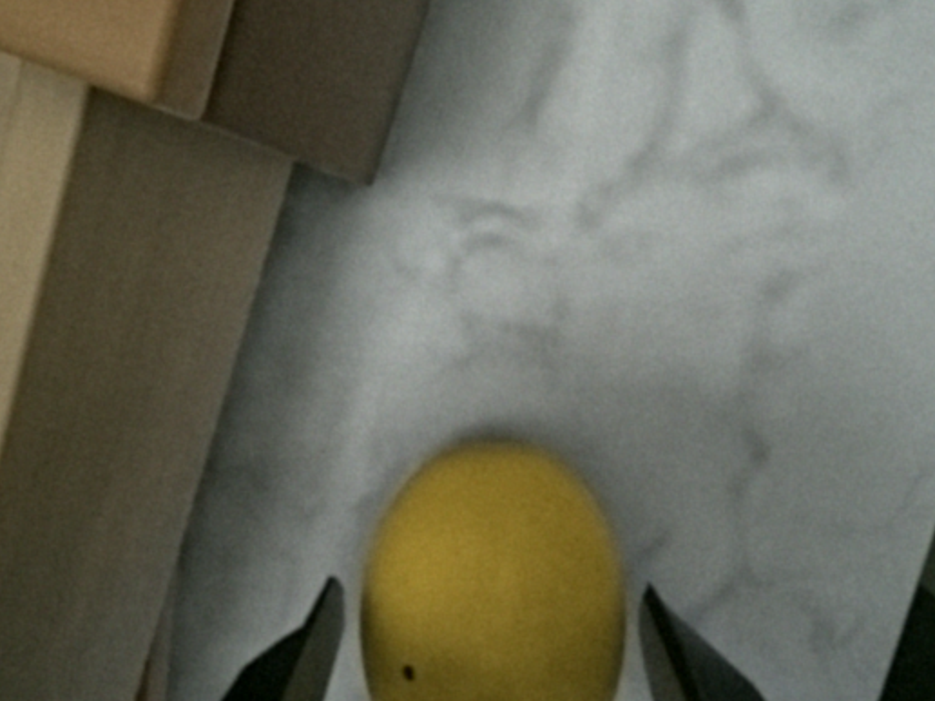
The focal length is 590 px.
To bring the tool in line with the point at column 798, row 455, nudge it right.
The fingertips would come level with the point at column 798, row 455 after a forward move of 2 centimetres.
